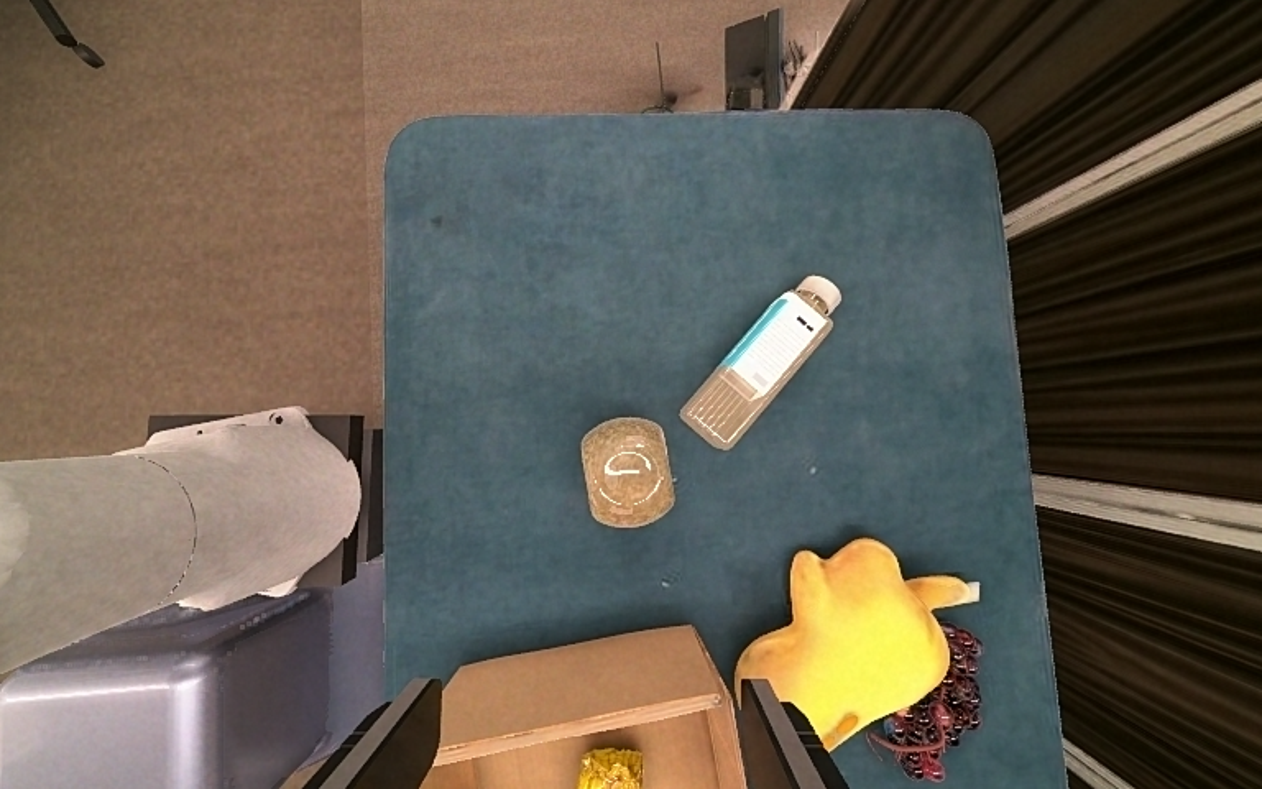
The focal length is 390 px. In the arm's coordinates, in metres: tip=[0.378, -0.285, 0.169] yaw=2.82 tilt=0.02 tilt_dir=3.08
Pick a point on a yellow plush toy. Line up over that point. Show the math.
Yellow plush toy: pixel (875, 664)
Going straight down, the gripper lands at: (613, 521)
Offset right in the picture ~ 0.217 m
Offset up in the picture ~ -0.117 m
Picture right, in the arm's axes = (cos(yaw), sin(yaw)) = (cos(2.82), sin(2.82)) = (-0.949, 0.316)
Picture up, in the arm's axes = (-sin(yaw), cos(yaw)) = (-0.316, -0.949)
Move = offset right * picture right + offset up * picture up = 0.217 * (-0.949, 0.316) + (-0.117) * (-0.316, -0.949) = (-0.169, 0.180) m
New position = tip + move = (0.378, -0.285) + (-0.169, 0.180) = (0.209, -0.105) m
Distance to move = sqrt((-0.169)**2 + 0.180**2) = 0.247 m
Lined up to begin with (within 0.02 m)? 0.247 >= 0.02, so no
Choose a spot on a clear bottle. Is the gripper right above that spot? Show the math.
Clear bottle: pixel (745, 365)
Going straight down, the gripper lands at: (613, 521)
Offset right in the picture ~ 0.125 m
Offset up in the picture ~ 0.138 m
Picture right, in the arm's axes = (cos(yaw), sin(yaw)) = (cos(2.82), sin(2.82)) = (-0.949, 0.316)
Picture up, in the arm's axes = (-sin(yaw), cos(yaw)) = (-0.316, -0.949)
Move = offset right * picture right + offset up * picture up = 0.125 * (-0.949, 0.316) + 0.138 * (-0.316, -0.949) = (-0.162, -0.091) m
New position = tip + move = (0.378, -0.285) + (-0.162, -0.091) = (0.216, -0.376) m
Distance to move = sqrt((-0.162)**2 + (-0.091)**2) = 0.186 m
Lined up (within 0.02 m)? 0.186 >= 0.02, so no
